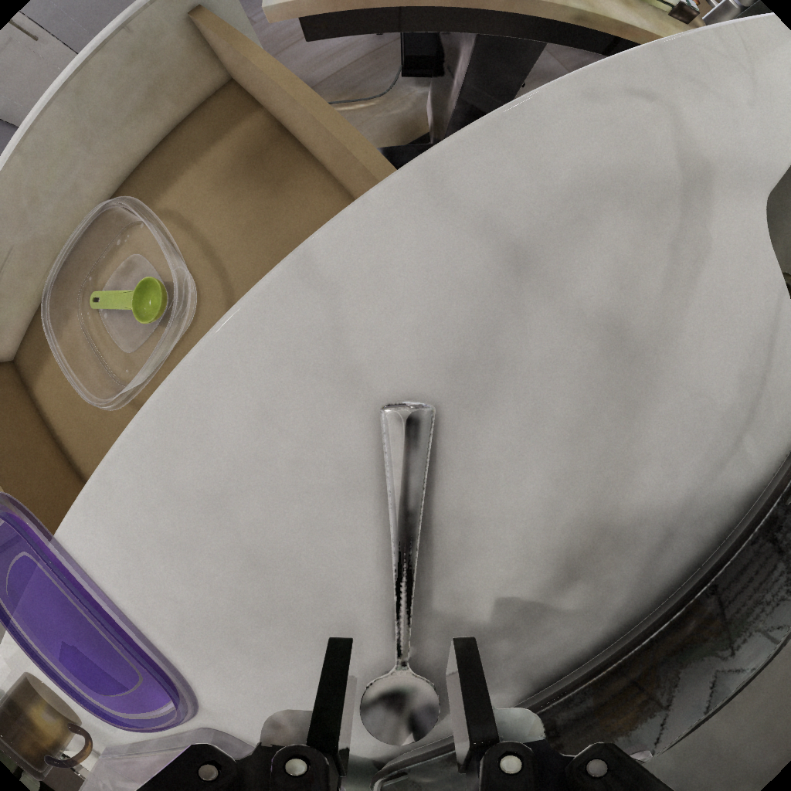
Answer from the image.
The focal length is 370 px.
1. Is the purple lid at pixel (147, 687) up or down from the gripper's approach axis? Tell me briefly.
It's down.
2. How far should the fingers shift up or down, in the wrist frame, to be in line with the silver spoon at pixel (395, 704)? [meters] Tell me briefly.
Roughly 0.065 m down.
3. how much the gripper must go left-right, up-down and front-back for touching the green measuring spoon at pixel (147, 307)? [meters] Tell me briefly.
Move 0.232 m left, 0.116 m up and 0.223 m forward.
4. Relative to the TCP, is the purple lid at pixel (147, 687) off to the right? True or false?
false
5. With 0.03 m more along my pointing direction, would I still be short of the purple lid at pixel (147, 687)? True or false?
false
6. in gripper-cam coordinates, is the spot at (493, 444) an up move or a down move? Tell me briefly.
Nudge it up.
